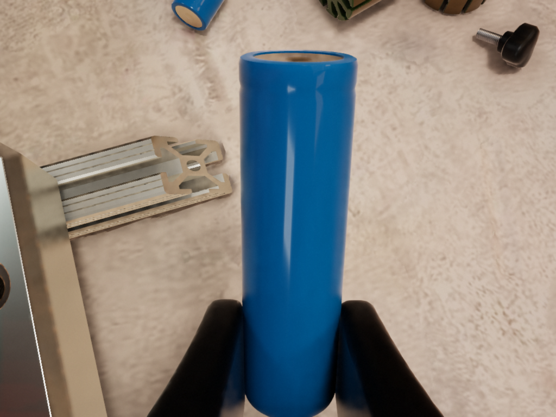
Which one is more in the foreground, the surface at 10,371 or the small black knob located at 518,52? the surface at 10,371
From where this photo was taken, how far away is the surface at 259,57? 3.2 in
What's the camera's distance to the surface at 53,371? 6.1 in
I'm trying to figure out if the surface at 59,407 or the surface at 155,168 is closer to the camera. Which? the surface at 59,407
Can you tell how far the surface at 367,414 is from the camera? 3.0 in
